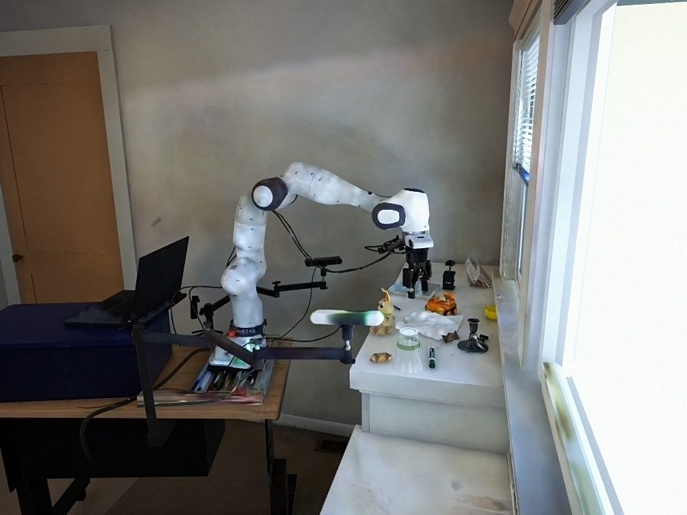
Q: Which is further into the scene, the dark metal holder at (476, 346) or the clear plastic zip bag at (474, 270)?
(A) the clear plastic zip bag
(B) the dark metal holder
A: A
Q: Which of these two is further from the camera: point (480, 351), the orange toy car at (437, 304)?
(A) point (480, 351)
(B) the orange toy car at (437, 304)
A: B
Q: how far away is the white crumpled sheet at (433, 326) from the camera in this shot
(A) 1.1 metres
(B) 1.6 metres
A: B
